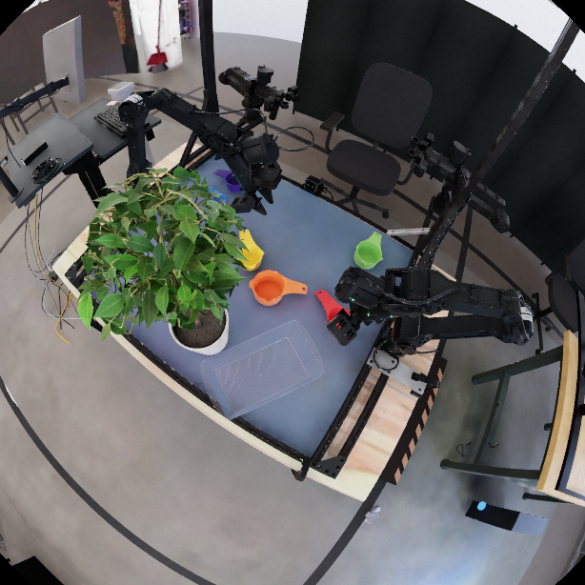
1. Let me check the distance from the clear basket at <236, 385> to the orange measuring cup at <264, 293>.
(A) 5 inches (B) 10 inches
B
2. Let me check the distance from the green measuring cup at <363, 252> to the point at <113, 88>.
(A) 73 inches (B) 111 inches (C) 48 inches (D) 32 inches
A
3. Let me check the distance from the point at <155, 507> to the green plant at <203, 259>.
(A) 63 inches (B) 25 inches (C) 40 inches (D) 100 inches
A
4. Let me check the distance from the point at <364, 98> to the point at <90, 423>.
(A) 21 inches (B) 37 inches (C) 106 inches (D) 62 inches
C
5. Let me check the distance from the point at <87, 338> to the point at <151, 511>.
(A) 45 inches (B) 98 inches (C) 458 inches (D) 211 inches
A
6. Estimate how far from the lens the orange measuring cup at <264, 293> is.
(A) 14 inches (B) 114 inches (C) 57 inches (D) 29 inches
D
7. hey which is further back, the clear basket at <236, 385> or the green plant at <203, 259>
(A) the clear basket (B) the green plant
A
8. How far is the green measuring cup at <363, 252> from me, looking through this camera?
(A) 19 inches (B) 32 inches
B
